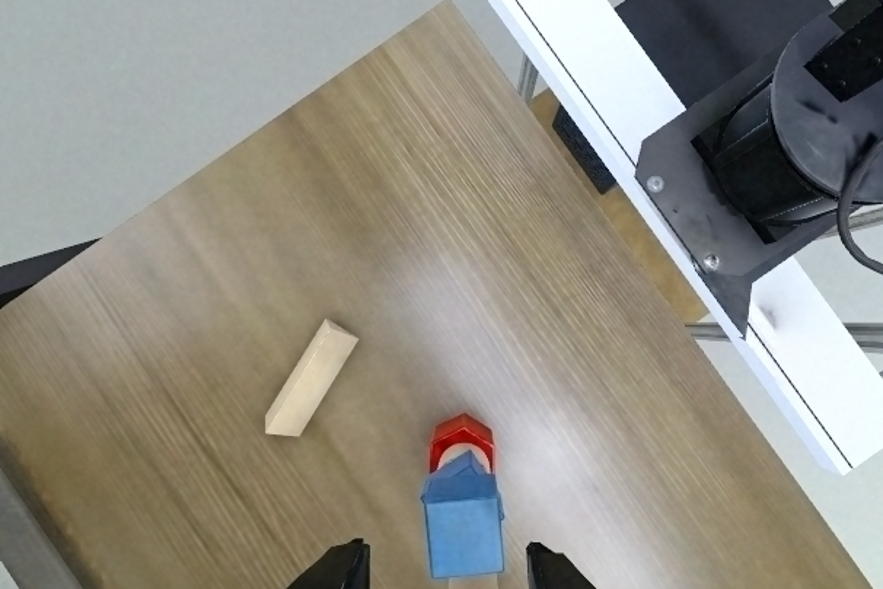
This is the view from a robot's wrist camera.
State the distance between the gripper fingertips and the wooden triangular prism at (315, 360). Answer in millimetres.
=> Approx. 173 mm.
Determine how far the end effector tips are from the blue cube at (462, 551). Answer in millimetres.
=> Approx. 29 mm.
How far does the hand need to go straight ahead to be even with the spot at (453, 59), in millimetres?
=> Approx. 150 mm.
In the direction the fingers point, how far is the red hexagonal block at (455, 430) ahead of the jaws, in millimetres?
=> Approx. 115 mm.
Teleop check — nudging the hand 70 mm forward, would it still be short of the spot at (590, 518)?
=> Yes.
Follow the gripper's pointing line: does it get within 13 mm of the red hexagonal block at (455, 430)?
=> No.
Where does the spot at (590, 518) sit laterally compared with the fingertips, in millimetres?
=> Right: 87 mm.
